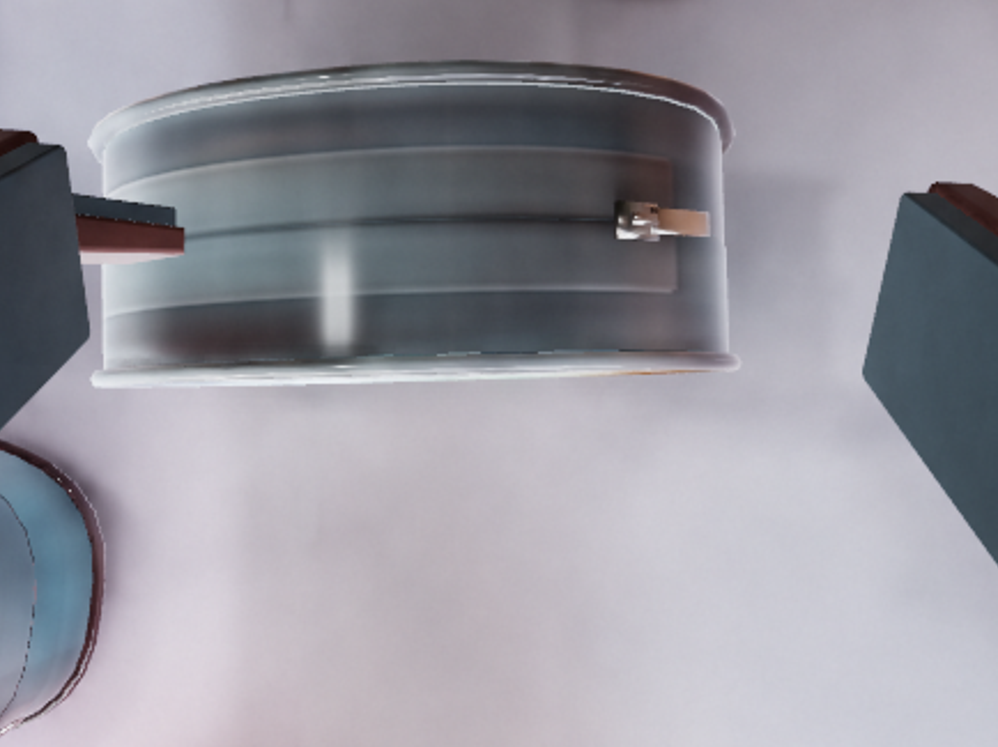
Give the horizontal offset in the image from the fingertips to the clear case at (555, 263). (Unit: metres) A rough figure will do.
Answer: From here, 0.01 metres right.
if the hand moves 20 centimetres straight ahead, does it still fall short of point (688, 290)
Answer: No
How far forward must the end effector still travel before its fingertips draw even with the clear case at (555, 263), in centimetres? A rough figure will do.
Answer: Approximately 9 centimetres.
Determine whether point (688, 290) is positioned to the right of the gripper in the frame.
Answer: Yes
